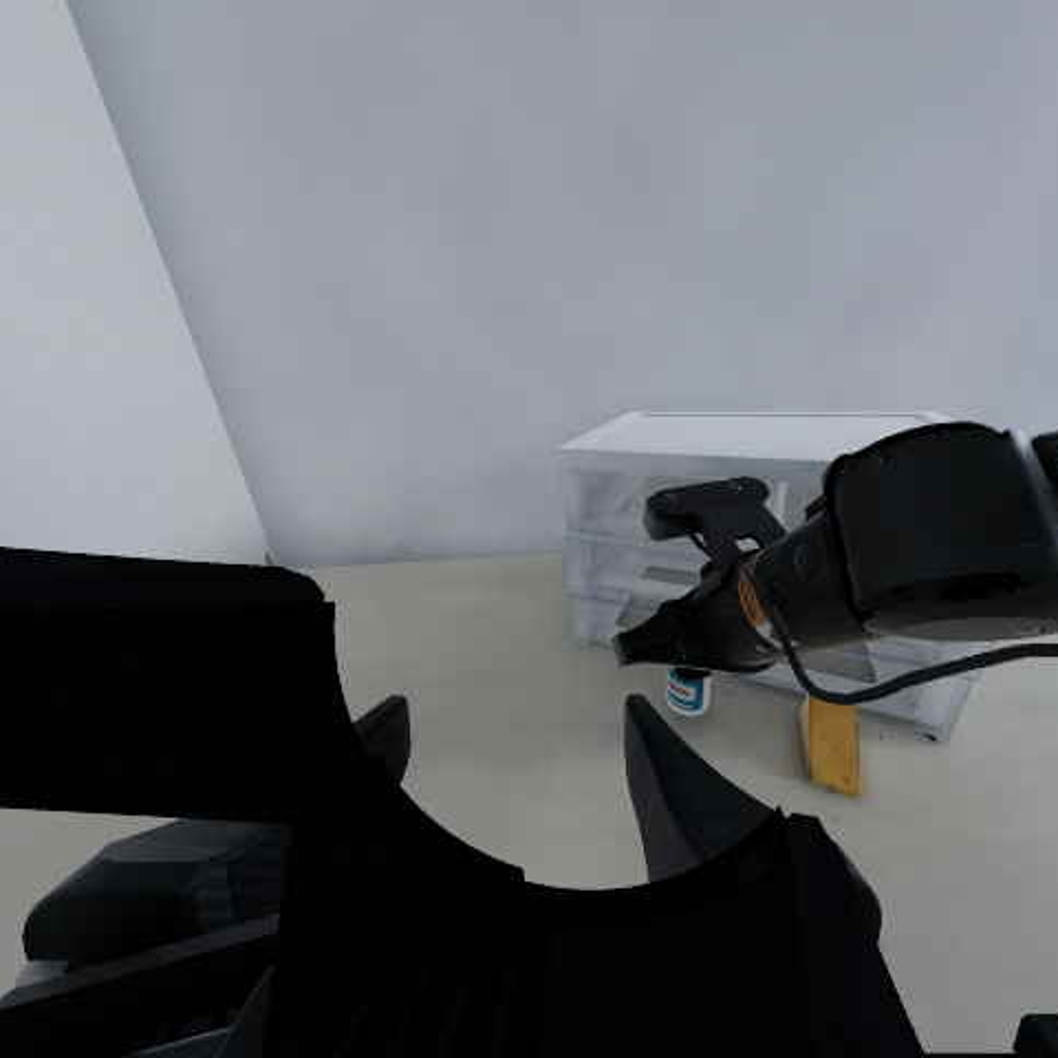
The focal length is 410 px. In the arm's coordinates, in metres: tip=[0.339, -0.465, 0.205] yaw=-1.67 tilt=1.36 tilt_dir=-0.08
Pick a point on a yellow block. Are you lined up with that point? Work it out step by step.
Yellow block: at (838, 741)
Where the gripper would land if it went straight down: (560, 1023)
Offset right in the picture ≈ 0.221 m
Offset up in the picture ≈ 0.136 m
Picture right, in the arm's axes = (cos(yaw), sin(yaw)) = (cos(-1.67), sin(-1.67)) = (-0.099, -0.995)
Picture up, in the arm's axes = (-sin(yaw), cos(yaw)) = (0.995, -0.099)
Move = offset right × picture right + offset up × picture up = 0.221 × (-0.099, -0.995) + 0.136 × (0.995, -0.099) = (0.113, -0.233) m
Target = tip + move = (0.339, -0.465) + (0.113, -0.233) = (0.452, -0.698) m
Distance to move = √(0.113² + (-0.233)²) = 0.259 m
Lined up (within 0.02 m)? 0.259 ≥ 0.02, so no
